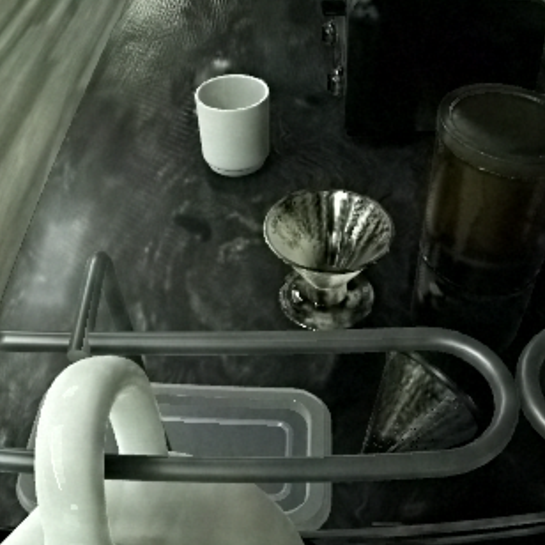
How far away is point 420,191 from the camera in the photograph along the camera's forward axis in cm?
70.5

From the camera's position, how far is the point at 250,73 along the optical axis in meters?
0.90

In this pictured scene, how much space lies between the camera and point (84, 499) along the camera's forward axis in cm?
9.3

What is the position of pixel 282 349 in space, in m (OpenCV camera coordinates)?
(0.002, 0.014, 0.122)

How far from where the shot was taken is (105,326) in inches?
22.92

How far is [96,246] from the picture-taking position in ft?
2.15

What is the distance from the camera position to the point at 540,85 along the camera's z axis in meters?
0.73

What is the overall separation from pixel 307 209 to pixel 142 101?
1.265 feet

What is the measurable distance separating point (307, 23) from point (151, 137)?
15.13 inches

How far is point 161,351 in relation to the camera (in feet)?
0.40

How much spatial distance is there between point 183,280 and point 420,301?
221 mm

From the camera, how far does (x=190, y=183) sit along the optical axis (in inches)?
28.58

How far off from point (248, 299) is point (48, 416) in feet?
1.66

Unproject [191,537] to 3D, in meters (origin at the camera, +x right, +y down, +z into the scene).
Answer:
(-0.015, 0.049, 0.116)
